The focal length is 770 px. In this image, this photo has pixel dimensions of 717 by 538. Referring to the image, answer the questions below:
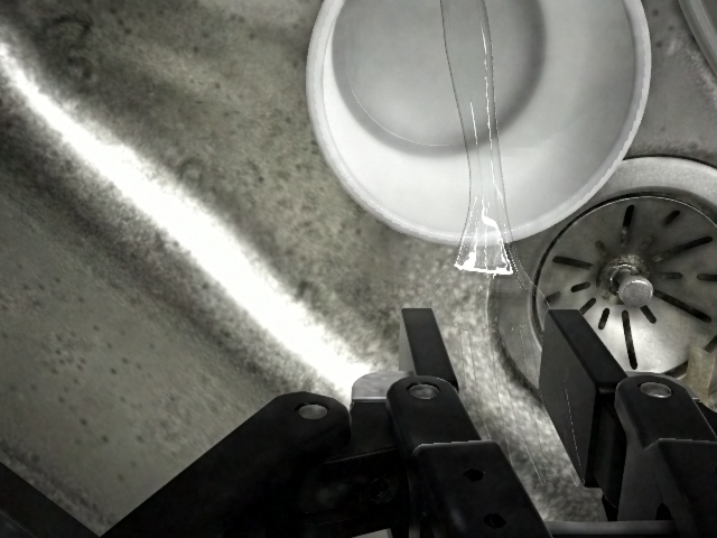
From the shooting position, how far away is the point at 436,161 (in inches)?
10.34

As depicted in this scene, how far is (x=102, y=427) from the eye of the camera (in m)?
0.211

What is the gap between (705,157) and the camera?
287mm

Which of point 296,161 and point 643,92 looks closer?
point 643,92

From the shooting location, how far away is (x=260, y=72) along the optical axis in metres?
0.267

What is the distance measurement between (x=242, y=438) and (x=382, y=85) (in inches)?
6.99

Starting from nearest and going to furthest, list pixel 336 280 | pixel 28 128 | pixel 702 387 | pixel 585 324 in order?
pixel 585 324, pixel 28 128, pixel 336 280, pixel 702 387

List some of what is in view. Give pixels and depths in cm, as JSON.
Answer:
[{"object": "clear utensil", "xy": [477, 272], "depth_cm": 17.4}]

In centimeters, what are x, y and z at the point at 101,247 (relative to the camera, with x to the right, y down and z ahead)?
(-8.9, -0.8, 26.6)

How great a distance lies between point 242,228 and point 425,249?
7.0 centimetres

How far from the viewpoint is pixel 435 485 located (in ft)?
0.311

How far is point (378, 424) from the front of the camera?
0.417 feet

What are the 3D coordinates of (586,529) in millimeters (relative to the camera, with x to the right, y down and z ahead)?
(29, 33, 98)

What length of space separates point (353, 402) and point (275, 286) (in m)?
0.163

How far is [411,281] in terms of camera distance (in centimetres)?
29.8

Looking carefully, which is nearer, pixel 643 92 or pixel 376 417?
pixel 376 417

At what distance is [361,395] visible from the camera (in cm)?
13.6
